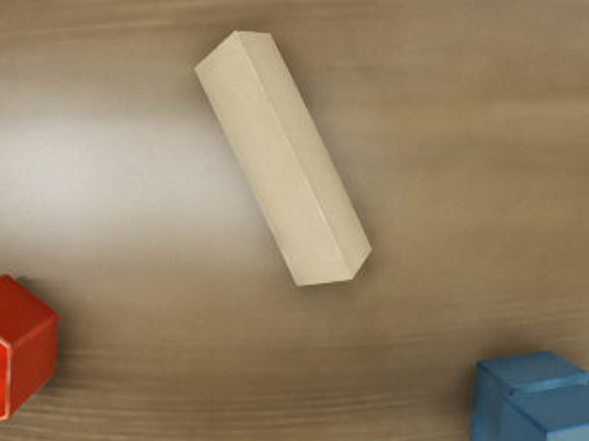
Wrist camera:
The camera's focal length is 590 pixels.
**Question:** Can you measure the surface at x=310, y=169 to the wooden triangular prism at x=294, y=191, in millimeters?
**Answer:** The distance is about 8 millimeters.

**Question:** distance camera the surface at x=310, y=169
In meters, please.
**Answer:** Maybe 0.164 meters.

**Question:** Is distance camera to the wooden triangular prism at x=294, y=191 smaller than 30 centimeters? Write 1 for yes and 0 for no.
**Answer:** 1

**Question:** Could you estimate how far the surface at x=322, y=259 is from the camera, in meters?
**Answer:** The camera is 0.169 meters from the surface at x=322, y=259.

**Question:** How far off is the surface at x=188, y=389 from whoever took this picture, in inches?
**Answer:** About 7.3 inches.

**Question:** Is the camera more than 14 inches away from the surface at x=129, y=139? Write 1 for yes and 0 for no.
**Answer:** 0

